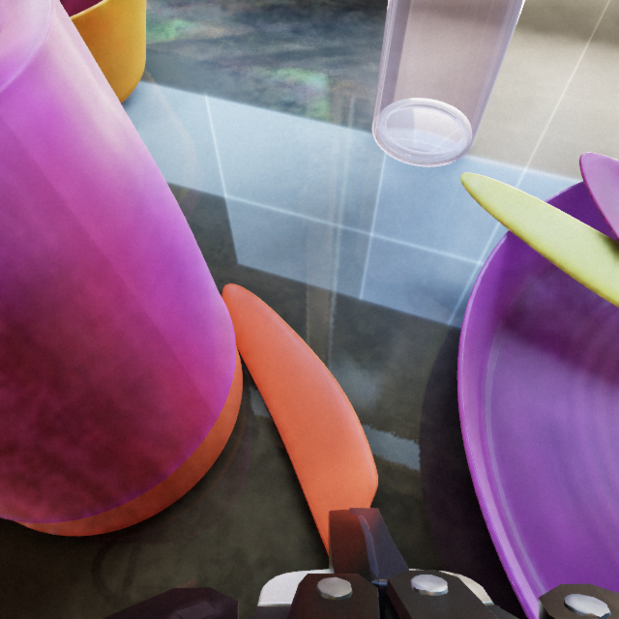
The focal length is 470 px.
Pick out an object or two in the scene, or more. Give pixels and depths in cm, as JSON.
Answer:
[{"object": "orange-red knife", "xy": [280, 354], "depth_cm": 13.9}, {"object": "yellow-green knife", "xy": [577, 256], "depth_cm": 13.3}]

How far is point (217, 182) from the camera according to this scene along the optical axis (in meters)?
0.183

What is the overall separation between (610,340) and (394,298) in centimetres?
6.6

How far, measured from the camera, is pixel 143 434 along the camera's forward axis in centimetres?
8.9

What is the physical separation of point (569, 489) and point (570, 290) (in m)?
0.064

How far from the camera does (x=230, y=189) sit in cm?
18.1

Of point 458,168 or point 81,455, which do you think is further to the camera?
point 458,168

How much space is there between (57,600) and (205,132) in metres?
0.170

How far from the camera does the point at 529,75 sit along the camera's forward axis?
0.223m

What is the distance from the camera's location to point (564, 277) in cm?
15.5

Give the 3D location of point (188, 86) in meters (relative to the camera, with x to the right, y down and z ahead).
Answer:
(-0.056, -0.103, 0.217)

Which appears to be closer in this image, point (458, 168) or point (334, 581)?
point (334, 581)

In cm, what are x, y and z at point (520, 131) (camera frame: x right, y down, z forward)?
(9.1, -7.6, 20.0)

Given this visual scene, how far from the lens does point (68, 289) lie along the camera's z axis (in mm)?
61

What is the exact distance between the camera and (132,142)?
0.071 metres

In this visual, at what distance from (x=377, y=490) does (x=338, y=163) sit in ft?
0.412

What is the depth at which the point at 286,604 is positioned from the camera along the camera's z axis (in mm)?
71

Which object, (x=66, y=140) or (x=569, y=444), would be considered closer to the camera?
(x=66, y=140)
